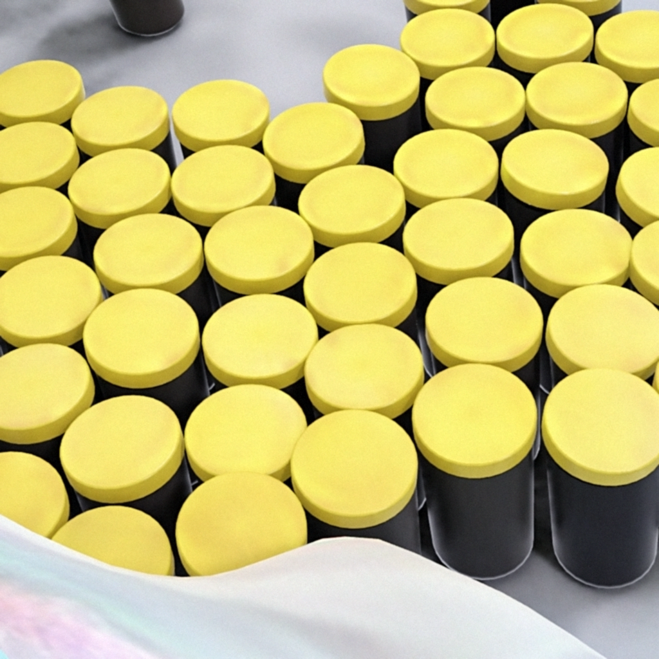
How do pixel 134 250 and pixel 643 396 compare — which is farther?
pixel 134 250

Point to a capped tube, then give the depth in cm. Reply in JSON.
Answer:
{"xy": [594, 439], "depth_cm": 34.2}

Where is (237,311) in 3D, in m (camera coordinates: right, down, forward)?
(-0.026, -0.005, 0.383)

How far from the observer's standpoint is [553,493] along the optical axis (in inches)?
14.13

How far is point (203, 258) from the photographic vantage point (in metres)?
0.404

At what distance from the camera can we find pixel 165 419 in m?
0.359

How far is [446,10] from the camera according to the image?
46.9 centimetres

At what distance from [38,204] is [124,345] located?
0.070 meters

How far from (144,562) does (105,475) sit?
0.028 meters

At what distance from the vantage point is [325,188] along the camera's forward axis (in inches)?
16.29

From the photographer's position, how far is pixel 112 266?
0.396m

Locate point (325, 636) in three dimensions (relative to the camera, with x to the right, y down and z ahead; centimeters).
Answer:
(-0.1, 6.3, 27.7)

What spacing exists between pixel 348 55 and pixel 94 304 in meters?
0.129

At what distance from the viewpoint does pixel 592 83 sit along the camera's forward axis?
437mm

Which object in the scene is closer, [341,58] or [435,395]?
[435,395]

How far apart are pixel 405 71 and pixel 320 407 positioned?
140mm

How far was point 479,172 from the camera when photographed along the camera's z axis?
413mm

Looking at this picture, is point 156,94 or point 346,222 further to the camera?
point 156,94
